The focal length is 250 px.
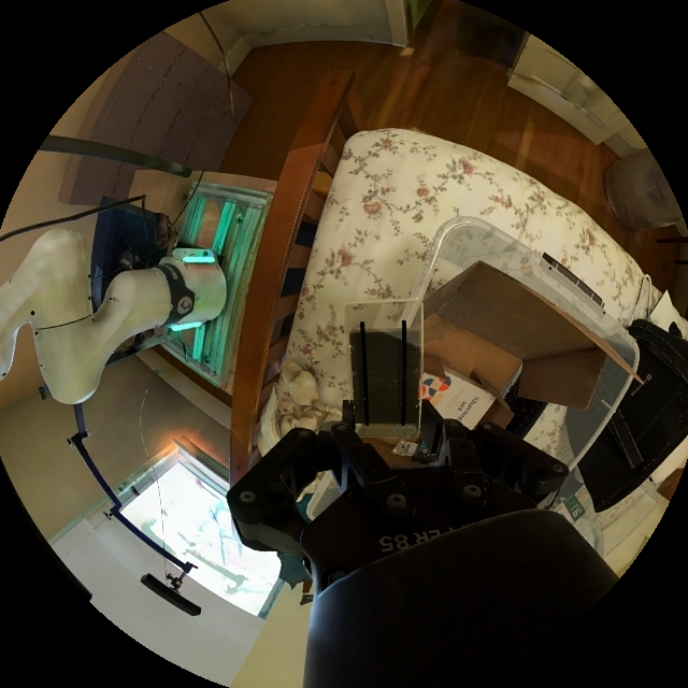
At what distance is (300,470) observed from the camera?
108mm

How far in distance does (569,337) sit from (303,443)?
0.406 meters

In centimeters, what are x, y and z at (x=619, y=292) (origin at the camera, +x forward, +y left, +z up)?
(34.7, -70.9, 13.1)

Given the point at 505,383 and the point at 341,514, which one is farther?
the point at 505,383

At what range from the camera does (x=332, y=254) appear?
507 mm

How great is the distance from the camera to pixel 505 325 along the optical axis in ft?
1.165

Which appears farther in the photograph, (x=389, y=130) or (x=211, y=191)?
(x=211, y=191)

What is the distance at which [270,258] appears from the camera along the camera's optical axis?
41.3 cm

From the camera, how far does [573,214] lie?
33.9 centimetres

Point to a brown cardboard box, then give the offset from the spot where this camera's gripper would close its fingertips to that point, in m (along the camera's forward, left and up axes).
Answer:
(515, 329), offset (0.184, -0.260, 0.072)

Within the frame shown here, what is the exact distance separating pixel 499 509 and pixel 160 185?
959mm

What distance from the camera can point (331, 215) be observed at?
19.07 inches

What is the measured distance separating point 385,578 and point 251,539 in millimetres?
61

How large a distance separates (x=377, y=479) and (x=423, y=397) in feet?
1.512

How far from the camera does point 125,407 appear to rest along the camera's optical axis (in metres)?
1.218

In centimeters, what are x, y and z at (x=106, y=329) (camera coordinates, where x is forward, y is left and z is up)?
(24.3, 34.0, 2.1)

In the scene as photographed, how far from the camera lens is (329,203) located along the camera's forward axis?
484 millimetres

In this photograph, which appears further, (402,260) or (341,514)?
(402,260)
